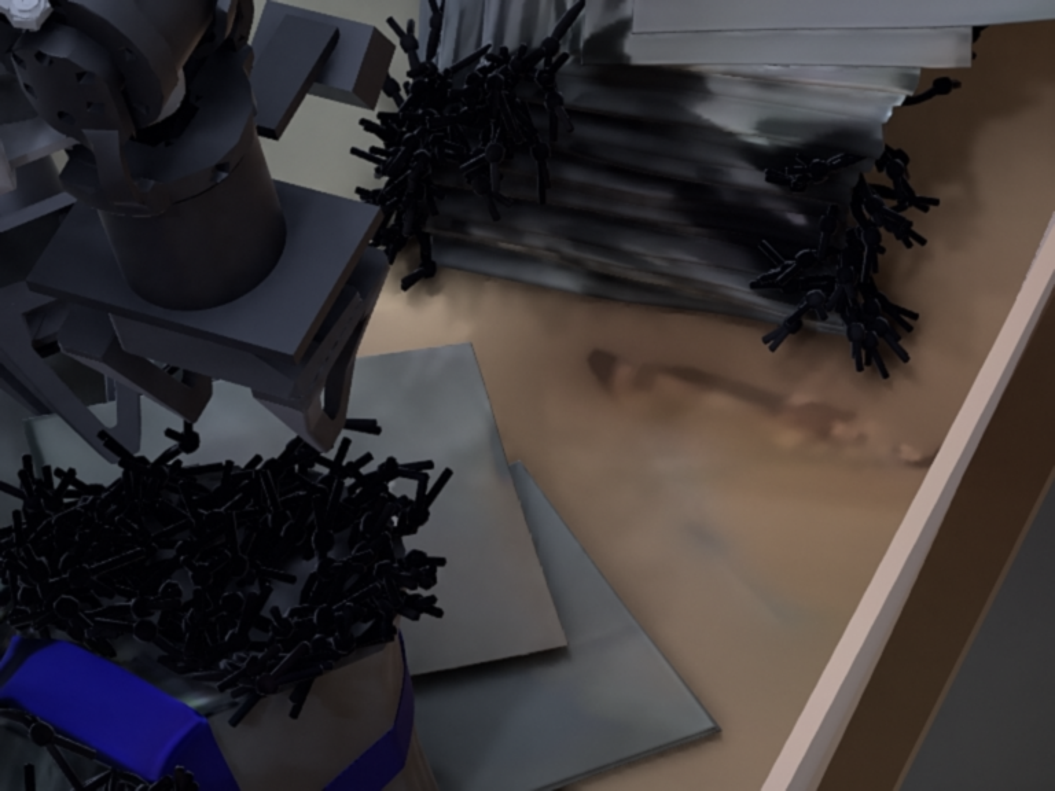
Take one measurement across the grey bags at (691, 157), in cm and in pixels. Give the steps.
True span ~ 24.0 cm
Edge pixels: (395, 104), (939, 202)
Apparent span = sqrt((939 - 395)**2 + (202 - 104)**2) = 553 px
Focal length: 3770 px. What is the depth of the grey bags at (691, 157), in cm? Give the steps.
Distance = focal length * true span / apparent span = 3770 * 24.0 / 553 = 163.6 cm
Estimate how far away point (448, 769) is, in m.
1.537
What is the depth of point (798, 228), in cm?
162.7
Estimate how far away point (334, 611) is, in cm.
134.3
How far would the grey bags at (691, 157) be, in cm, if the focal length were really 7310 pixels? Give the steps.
Distance = focal length * true span / apparent span = 7310 * 24.0 / 553 = 317.3 cm
